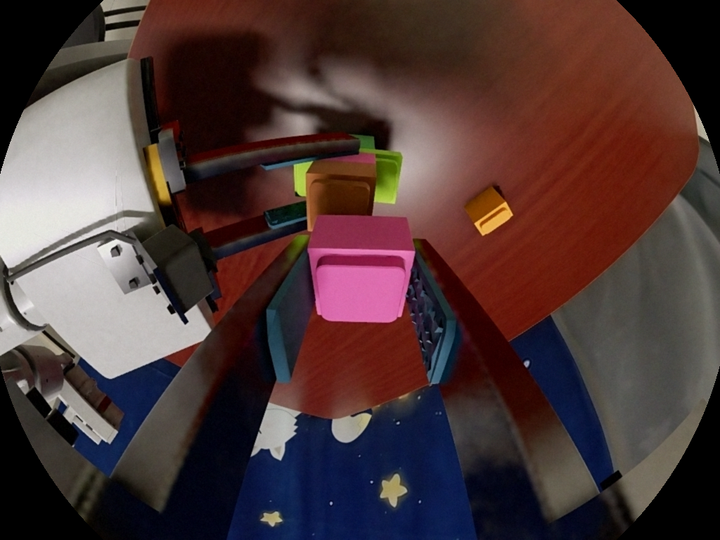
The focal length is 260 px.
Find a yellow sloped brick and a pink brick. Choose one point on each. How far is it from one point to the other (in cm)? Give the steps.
Yellow sloped brick: pixel (485, 210), depth: about 18.3 cm
Pink brick: pixel (370, 259), depth: about 7.4 cm
Difference in the image plane: about 10.6 cm
Depth difference = 18.3 - 7.4 = 10.9 cm
Total distance = sqrt(difference in the image plane^2 + depth difference^2) = sqrt(10.6^2 + 10.9^2) = 15.2 cm
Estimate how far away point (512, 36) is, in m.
0.106
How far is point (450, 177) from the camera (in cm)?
19.1
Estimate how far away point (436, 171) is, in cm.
18.8
